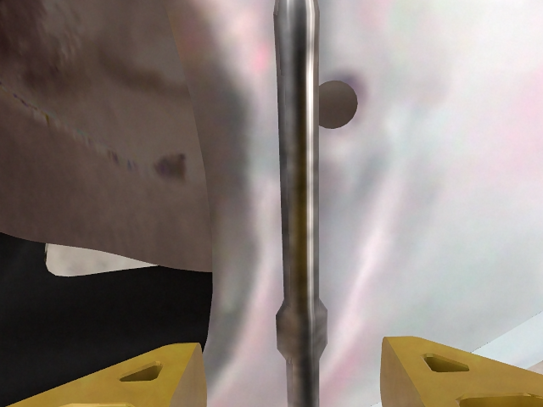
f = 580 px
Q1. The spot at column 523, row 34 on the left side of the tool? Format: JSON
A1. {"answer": false}

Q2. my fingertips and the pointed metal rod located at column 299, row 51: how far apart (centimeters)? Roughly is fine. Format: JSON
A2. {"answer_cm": 5}

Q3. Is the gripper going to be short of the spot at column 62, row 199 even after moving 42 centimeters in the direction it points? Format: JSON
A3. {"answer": false}

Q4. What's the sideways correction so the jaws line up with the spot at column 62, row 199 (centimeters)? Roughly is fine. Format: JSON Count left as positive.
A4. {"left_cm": 13}

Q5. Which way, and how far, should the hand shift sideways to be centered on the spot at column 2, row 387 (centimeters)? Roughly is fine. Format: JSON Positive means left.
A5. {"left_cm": 12}

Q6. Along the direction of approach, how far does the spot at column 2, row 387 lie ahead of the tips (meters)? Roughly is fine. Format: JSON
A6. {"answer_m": 0.10}

